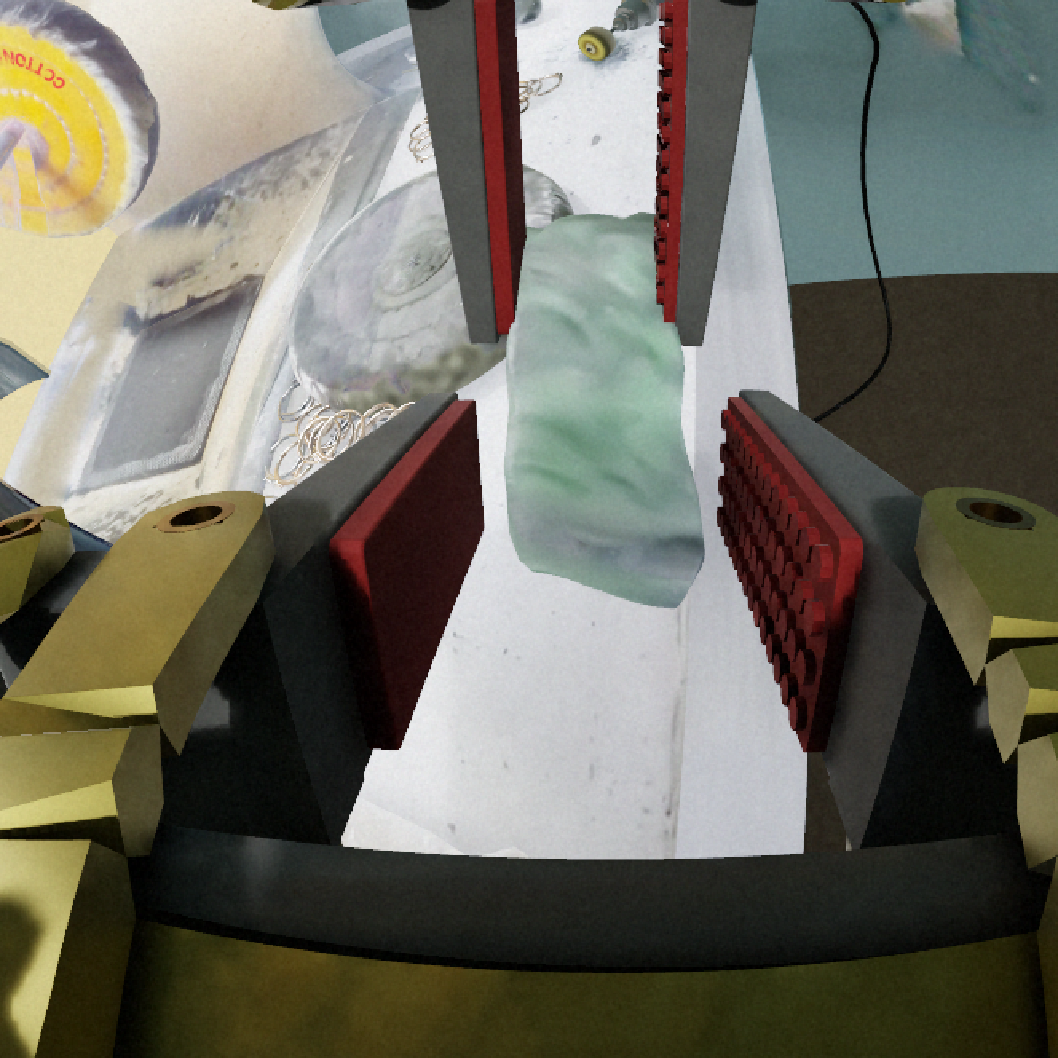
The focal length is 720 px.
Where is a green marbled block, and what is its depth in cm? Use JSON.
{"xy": [597, 398], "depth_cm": 10.8}
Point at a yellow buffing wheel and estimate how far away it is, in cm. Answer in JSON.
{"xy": [59, 166], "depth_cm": 25.1}
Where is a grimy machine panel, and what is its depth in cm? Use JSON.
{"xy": [146, 288], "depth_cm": 45.1}
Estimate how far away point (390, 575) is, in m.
0.063
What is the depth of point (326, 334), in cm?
25.7
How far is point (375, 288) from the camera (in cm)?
25.8
